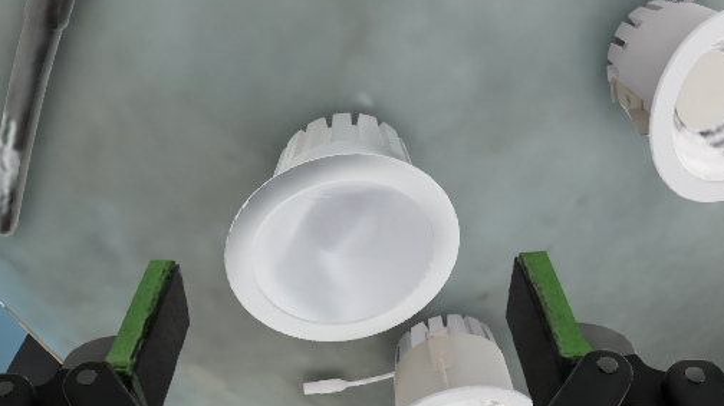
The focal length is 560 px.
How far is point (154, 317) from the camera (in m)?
0.120
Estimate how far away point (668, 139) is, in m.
0.148
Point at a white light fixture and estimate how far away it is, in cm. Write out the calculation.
Pixel: (375, 237)
Opposite edges: (281, 331), (408, 155)
Apparent size = √((408 − 281)² + (331 − 155)²) = 217 px
Physical size ≈ 6.8 cm
Depth = focal length × physical size ÷ apparent size = 560 × 6.8 ÷ 217 = 17.5 cm
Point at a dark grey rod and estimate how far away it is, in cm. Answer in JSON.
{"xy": [9, 194], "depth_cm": 20.4}
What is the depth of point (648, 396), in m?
0.094
